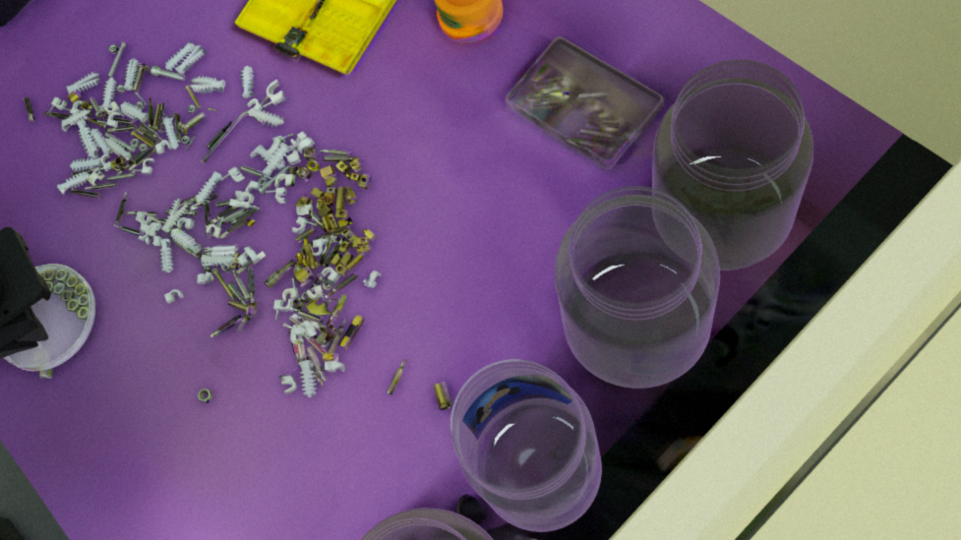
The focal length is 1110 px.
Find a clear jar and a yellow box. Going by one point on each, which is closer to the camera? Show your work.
Clear jar: at (638, 240), depth: about 80.4 cm
Yellow box: at (344, 4), depth: about 96.3 cm
Comparison: 80.4 < 96.3
Closer: clear jar
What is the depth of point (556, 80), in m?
0.89
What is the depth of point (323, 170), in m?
0.92
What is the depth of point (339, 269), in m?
0.88
